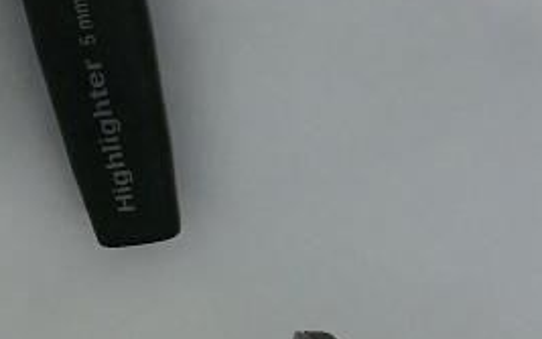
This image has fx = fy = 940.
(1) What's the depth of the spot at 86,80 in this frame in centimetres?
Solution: 19.0
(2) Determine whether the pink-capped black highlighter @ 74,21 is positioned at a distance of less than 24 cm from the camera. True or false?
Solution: true
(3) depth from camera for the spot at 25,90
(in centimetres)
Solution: 20.8
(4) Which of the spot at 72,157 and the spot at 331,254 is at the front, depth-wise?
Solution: spot at 72,157
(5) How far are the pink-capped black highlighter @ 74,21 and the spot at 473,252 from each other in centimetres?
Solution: 11.6
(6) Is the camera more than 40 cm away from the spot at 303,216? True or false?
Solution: false
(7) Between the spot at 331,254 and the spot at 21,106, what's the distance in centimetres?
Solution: 8.4
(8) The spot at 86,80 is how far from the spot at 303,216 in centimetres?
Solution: 6.7
